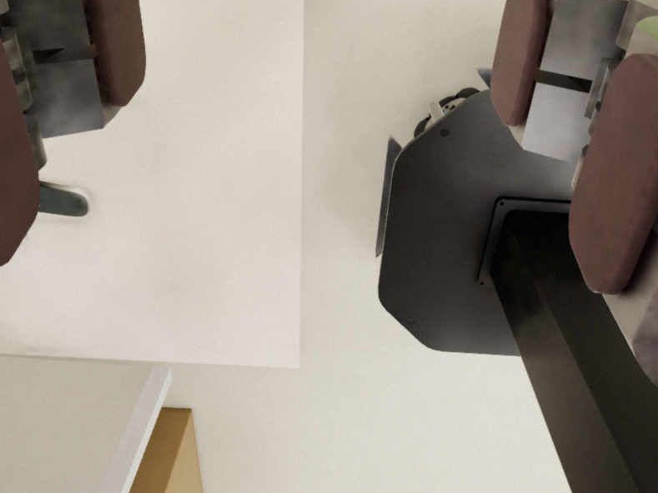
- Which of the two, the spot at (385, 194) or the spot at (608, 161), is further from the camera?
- the spot at (385, 194)
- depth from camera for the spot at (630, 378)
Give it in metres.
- approx. 0.56 metres
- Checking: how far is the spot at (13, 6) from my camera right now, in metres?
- approx. 0.10 metres
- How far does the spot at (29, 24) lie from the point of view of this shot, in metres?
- approx. 0.10 metres
